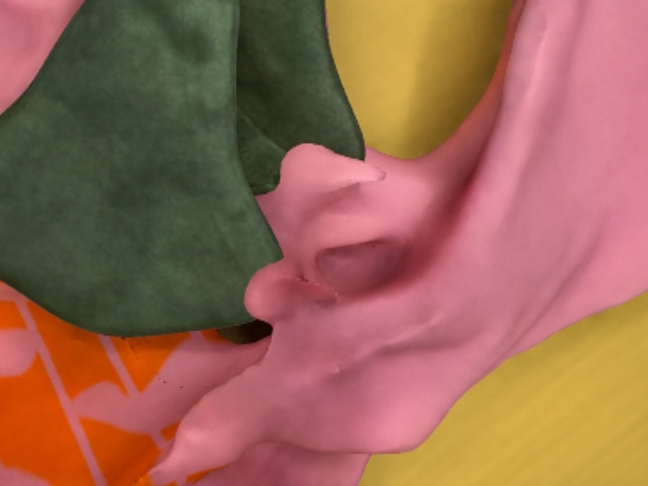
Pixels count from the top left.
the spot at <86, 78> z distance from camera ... 19.2 cm
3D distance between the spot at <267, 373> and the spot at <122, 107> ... 6.4 cm
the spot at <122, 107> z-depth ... 19.2 cm
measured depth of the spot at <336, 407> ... 21.2 cm
